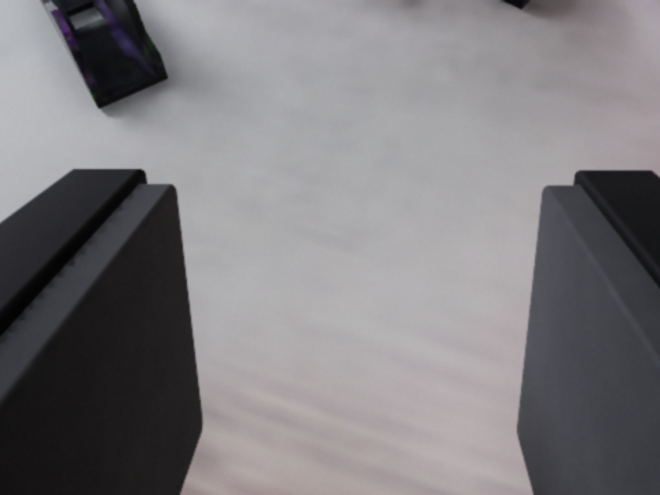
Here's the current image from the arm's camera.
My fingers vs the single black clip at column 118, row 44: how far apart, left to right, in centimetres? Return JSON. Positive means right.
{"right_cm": -5.8}
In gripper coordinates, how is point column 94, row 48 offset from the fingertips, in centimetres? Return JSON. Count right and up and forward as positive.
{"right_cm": -6.3, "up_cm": 0.8, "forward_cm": 10.7}
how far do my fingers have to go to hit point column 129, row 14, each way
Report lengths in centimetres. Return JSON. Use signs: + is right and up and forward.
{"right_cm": -5.1, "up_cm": 1.6, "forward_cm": 9.8}
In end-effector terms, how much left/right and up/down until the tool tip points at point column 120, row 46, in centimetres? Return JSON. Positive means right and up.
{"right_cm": -5.7, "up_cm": 0.8}
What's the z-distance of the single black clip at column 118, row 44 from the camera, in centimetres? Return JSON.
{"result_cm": 16.6}
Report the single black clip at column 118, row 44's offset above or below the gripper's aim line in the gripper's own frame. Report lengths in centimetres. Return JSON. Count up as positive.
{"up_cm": 0.8}
